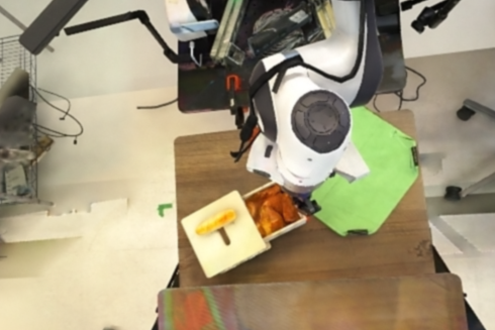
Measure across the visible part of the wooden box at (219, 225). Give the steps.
Physical span ≈ 15.2 cm
Edges: (208, 204), (240, 263)
Span in pixels = √((240 - 208)² + (263 - 204)²) = 67 px
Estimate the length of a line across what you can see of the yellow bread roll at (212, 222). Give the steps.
Physical span ≈ 9.9 cm
Edges: (195, 231), (235, 211)
Span in pixels = √((235 - 195)² + (231 - 211)²) = 45 px
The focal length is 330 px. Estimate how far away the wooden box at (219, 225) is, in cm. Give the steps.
Distance from the camera = focal length · physical span / span in pixels = 330 · 15.2 / 67 = 74.9 cm
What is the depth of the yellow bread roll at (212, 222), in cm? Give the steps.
Distance from the camera = focal length · physical span / span in pixels = 330 · 9.9 / 45 = 72.6 cm
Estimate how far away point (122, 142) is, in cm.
171.6
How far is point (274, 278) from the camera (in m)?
0.818
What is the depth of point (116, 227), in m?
1.656
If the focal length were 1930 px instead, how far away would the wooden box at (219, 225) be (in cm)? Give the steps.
Distance from the camera = focal length · physical span / span in pixels = 1930 · 15.2 / 67 = 437.9 cm
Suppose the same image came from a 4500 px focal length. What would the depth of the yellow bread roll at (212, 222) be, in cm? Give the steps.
Distance from the camera = focal length · physical span / span in pixels = 4500 · 9.9 / 45 = 990.0 cm
